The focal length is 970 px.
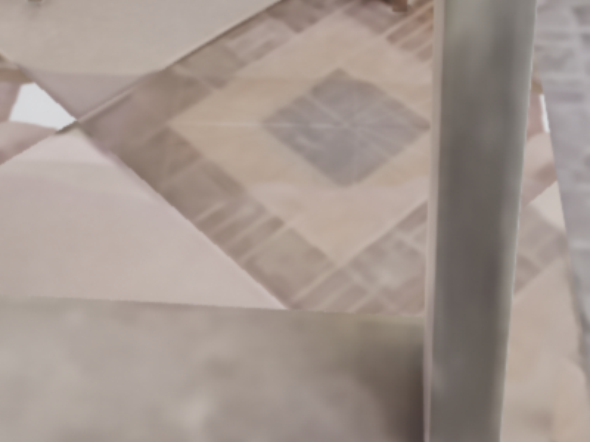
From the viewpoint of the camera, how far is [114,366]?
33.5 cm

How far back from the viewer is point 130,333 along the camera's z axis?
1.128 feet

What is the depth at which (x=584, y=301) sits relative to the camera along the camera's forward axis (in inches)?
35.25

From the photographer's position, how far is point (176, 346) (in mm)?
340

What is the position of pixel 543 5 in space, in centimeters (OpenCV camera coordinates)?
(29.5, -25.7, 117.0)

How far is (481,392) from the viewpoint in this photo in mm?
273

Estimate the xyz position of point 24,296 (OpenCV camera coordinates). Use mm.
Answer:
(-99, 28, 354)

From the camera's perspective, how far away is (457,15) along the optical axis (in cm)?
22.0

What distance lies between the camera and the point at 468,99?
0.755ft

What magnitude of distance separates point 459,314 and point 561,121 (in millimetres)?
829

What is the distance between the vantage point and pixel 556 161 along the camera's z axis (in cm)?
100.7

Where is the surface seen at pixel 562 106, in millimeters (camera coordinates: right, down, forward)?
(288, -123, 1058)

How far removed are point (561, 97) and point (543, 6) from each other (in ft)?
0.52

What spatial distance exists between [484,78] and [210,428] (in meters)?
0.15

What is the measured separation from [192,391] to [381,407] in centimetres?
6.4

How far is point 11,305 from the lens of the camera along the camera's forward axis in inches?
13.84

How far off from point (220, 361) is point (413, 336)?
0.07 metres
